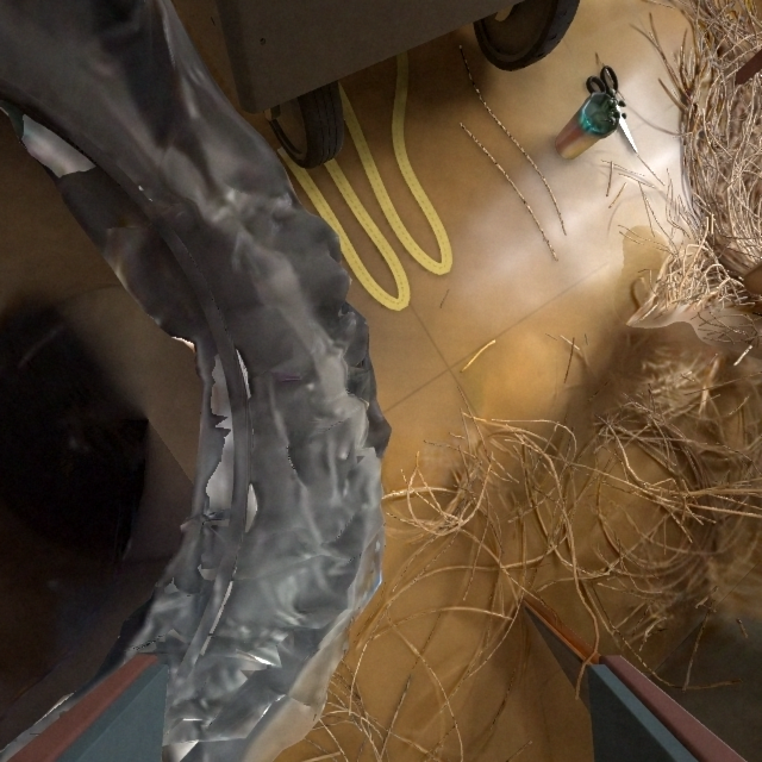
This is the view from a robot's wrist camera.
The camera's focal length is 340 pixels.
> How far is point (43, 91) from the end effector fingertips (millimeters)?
about 249 mm
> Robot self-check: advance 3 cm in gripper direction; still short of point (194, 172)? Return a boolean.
true
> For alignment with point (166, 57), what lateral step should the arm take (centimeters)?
left by 9.1 cm
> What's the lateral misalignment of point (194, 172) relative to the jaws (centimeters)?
left by 8.2 cm
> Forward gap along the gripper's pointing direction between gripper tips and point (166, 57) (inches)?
about 1.5 in
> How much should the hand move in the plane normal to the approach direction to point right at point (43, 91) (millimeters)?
left by 145 mm / up by 198 mm
